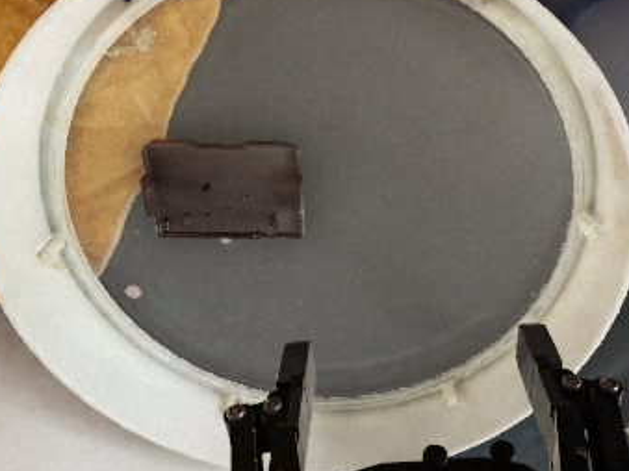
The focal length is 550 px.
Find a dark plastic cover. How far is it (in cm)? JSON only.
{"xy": [268, 182], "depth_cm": 20.2}
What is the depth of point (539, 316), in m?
0.249
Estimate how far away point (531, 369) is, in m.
0.165
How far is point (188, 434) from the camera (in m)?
0.237
